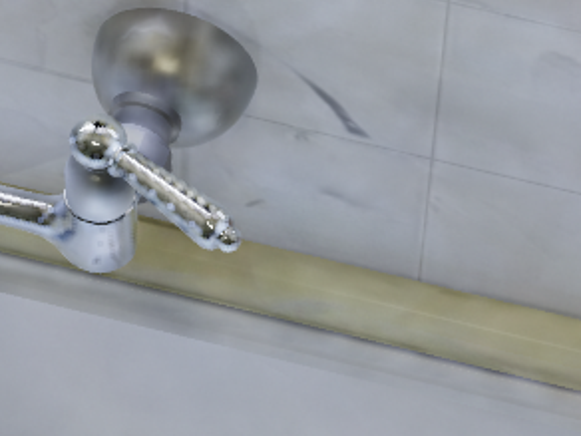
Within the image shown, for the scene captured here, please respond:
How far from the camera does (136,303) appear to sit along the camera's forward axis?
1966 millimetres

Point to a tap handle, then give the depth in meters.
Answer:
(108, 136), 1.744 meters

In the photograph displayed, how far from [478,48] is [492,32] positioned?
0.044ft

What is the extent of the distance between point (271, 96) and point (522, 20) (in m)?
0.135

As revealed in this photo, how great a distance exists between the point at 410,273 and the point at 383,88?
0.132m

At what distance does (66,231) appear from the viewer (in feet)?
5.869

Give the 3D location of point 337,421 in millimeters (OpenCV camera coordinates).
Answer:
(21, 90, 1976)

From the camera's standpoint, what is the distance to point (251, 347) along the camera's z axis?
1.966 metres

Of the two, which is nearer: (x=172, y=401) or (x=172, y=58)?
(x=172, y=58)

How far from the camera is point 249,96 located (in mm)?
1848

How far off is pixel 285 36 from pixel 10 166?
0.185 meters

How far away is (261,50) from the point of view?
183.6 cm

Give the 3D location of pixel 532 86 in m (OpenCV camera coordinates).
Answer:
(0.098, -0.053, 1.808)

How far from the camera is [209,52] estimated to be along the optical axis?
1825 mm

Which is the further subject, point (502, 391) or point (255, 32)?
point (502, 391)

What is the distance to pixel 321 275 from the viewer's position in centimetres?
194.6

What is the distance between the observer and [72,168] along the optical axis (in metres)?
1.761
